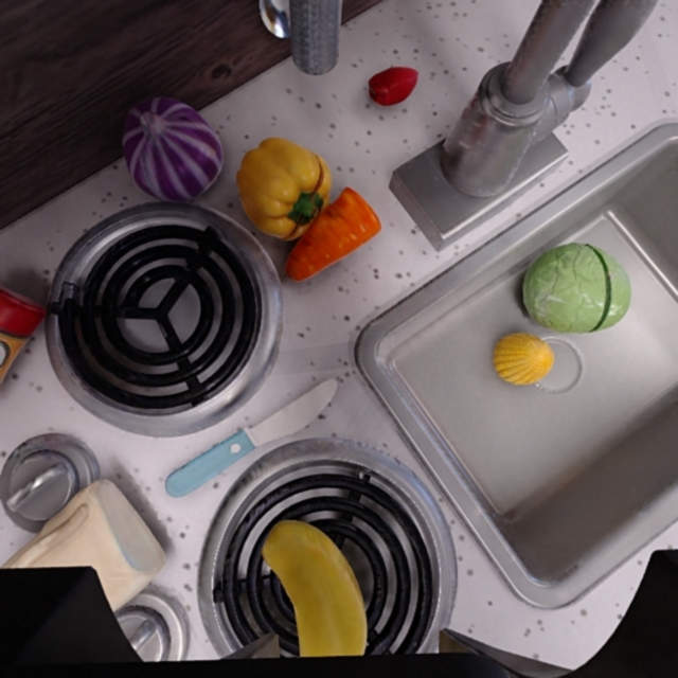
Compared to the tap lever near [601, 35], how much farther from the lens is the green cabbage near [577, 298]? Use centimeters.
7.7

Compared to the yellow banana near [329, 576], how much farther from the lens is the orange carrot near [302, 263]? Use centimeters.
4.9

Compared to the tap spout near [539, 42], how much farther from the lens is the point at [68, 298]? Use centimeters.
7.5

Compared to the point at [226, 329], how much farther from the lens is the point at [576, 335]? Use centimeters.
8.6

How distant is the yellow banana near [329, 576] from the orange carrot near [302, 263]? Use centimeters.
15.3

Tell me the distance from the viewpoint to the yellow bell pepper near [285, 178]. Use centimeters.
21.1

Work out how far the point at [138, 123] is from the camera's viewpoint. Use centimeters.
21.8

